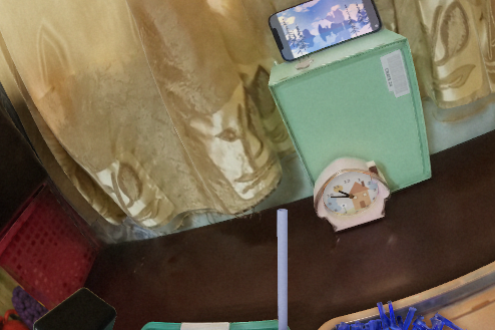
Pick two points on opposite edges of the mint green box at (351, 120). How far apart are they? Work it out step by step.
Actual size: about 20.0 cm
Edge pixels: (291, 139), (420, 99)
Size in pixels = sqrt((420 - 291)^2 + (139 - 99)^2) = 135 px
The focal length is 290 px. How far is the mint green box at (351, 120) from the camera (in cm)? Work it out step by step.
Distance from the camera = focal length * actual size / size in pixels = 290 * 20.0 / 135 = 43.0 cm
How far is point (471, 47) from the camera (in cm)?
36.2
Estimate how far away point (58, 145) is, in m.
0.472
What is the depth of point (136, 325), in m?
0.395
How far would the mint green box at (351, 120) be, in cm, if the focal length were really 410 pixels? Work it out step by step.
Distance from the camera = focal length * actual size / size in pixels = 410 * 20.0 / 135 = 60.7 cm
